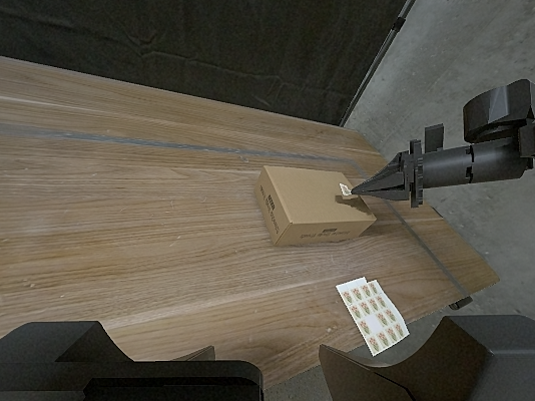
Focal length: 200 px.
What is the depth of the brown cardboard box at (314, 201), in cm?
42.5
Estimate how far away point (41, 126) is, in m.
0.366
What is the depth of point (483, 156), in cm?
27.9
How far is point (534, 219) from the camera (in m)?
0.515
